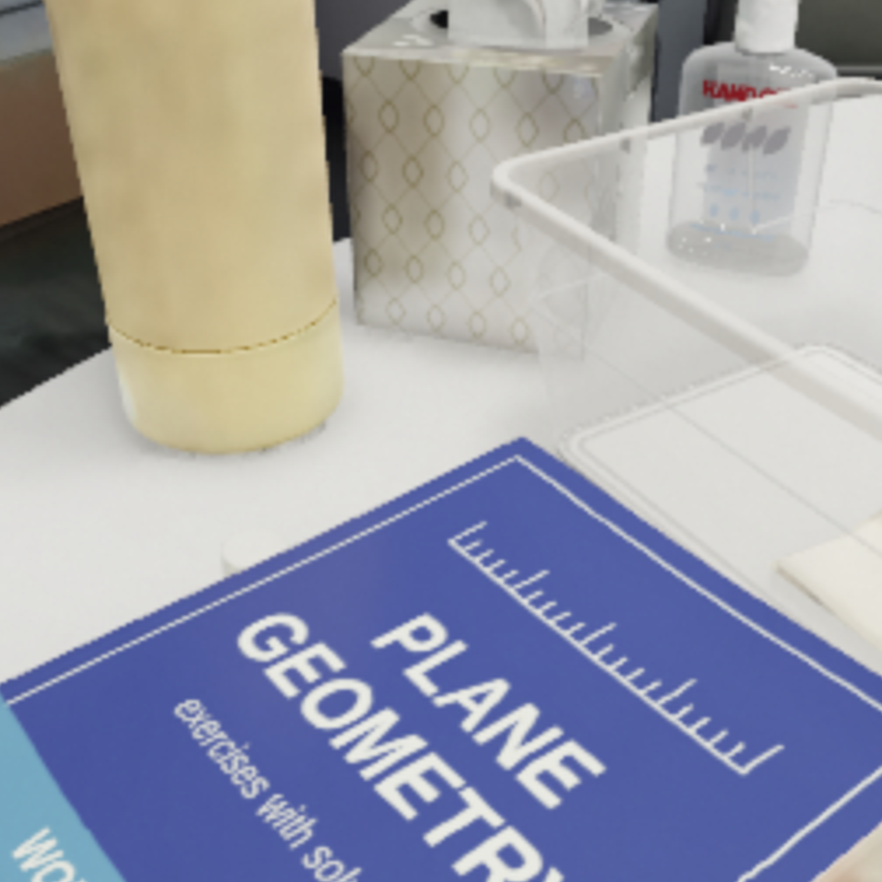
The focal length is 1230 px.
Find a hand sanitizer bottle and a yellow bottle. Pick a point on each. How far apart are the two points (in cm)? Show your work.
Hand sanitizer bottle: at (771, 29), depth ≈ 56.0 cm
Yellow bottle: at (211, 145), depth ≈ 42.0 cm
Offset in the image plane ≈ 24.0 cm
Depth offset = 56.0 - 42.0 = 14.0 cm
Total distance = √(offset in the image plane² + depth offset²) = √(24.0² + 14.0²) = 27.8 cm
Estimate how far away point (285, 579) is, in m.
0.367
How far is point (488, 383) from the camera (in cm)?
54.1
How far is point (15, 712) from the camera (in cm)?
32.4
